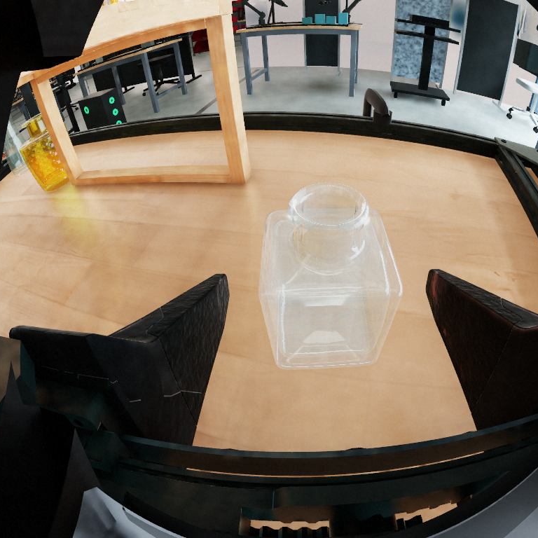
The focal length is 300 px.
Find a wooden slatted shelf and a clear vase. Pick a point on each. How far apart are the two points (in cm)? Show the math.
Wooden slatted shelf: at (146, 18), depth ≈ 9.4 cm
Clear vase: at (333, 291), depth ≈ 10.5 cm
Offset across the image ≈ 15.1 cm
Depth offset = 10.5 − 9.4 = 1.1 cm
Straight-line distance = √(offset across the image² + depth offset²) = √(15.1² + 1.1²) = 15.1 cm
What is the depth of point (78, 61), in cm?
18.1
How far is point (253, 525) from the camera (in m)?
0.099
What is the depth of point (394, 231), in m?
0.221
